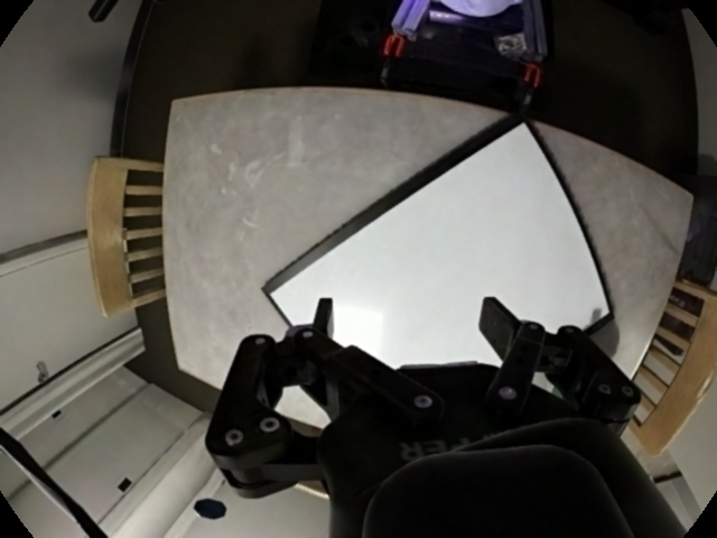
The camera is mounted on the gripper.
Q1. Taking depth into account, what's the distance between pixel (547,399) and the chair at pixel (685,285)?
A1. roughly 30.1 inches

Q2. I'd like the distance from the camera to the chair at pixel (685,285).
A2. roughly 14.4 inches

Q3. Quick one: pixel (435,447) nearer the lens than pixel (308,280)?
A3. yes

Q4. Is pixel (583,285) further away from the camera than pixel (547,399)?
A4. yes

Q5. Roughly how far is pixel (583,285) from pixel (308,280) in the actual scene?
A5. roughly 20.2 inches

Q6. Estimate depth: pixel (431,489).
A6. roughly 1.0 inches

